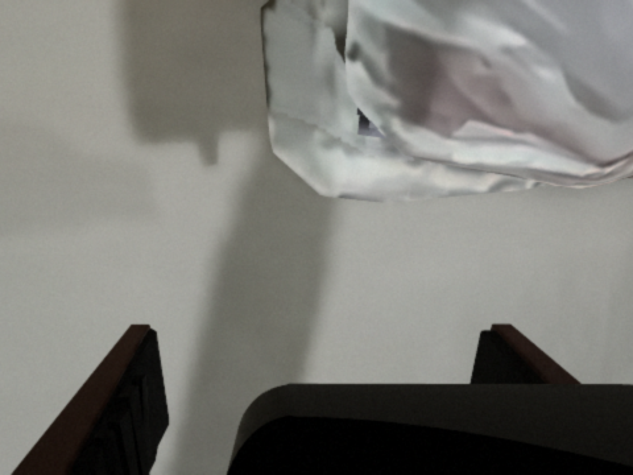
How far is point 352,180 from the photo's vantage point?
23.4 cm

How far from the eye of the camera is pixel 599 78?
0.24 meters

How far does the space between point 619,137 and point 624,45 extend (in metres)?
0.05

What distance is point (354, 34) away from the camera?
20.5 centimetres

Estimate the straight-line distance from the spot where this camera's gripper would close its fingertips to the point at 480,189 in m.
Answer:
0.21

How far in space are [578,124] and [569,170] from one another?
2.9 centimetres

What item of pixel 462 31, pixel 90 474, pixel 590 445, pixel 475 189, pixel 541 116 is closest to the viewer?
pixel 590 445

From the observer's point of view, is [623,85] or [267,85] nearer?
[267,85]

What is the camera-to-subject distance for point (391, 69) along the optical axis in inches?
8.18

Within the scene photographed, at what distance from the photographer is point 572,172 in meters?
0.26

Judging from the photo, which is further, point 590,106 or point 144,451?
point 590,106

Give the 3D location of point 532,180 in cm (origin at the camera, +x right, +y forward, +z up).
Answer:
(13.9, 26.8, 3.8)

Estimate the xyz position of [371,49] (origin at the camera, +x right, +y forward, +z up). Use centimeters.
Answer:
(2.8, 20.5, 9.8)

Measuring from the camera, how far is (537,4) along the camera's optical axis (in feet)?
0.73

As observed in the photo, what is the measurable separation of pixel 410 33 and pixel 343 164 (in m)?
0.07

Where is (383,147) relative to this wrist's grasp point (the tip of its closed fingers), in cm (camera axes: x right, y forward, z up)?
(3.9, 14.8, 8.8)

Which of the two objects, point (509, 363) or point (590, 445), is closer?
point (590, 445)

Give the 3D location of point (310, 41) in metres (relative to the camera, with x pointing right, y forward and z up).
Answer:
(-0.004, 0.223, 0.112)

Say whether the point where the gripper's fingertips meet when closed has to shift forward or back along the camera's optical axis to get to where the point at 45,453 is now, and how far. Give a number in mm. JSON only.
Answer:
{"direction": "back", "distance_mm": 40}

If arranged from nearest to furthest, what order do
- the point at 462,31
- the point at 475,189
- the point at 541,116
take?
the point at 462,31
the point at 541,116
the point at 475,189

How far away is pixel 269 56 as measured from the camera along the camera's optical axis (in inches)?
8.46

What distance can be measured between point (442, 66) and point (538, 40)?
6.1 centimetres

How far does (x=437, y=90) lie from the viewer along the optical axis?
0.21 m

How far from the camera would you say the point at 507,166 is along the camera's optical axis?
0.25 metres

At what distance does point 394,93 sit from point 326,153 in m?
0.05

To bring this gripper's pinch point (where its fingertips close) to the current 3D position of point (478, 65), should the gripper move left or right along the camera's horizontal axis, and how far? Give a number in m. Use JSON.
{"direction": "right", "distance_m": 0.085}

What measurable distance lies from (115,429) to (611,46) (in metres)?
0.30
